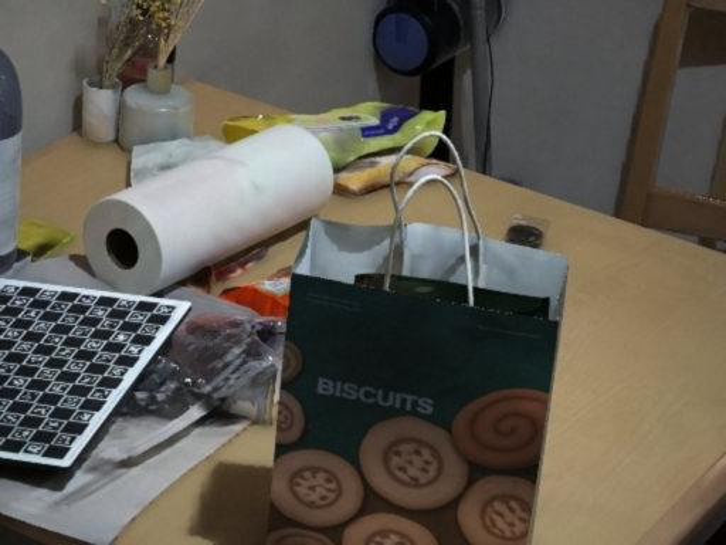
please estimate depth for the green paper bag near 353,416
1.87 meters
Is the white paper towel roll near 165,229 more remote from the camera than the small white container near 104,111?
no
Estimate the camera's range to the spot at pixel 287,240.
2.49 meters
